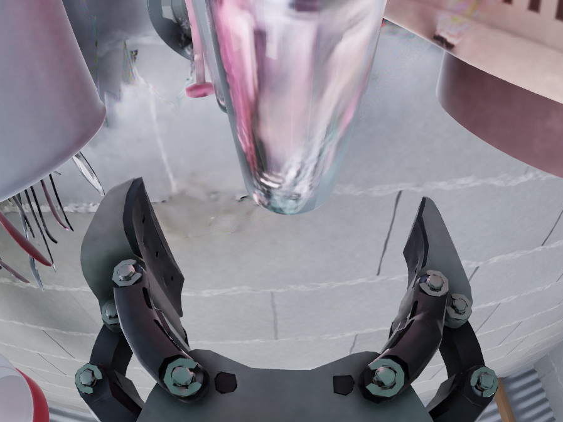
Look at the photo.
the spot at pixel (461, 9) side-to-side offset from the fingertips: 3.1 inches to the right
the spot at pixel (548, 115) forward distance from tips along the gripper's axis: 1.1 inches
the spot at pixel (461, 9) forward distance from tips along the gripper's axis: 1.8 inches
side shift to align with the spot at pixel (548, 115): 5.5 inches to the right
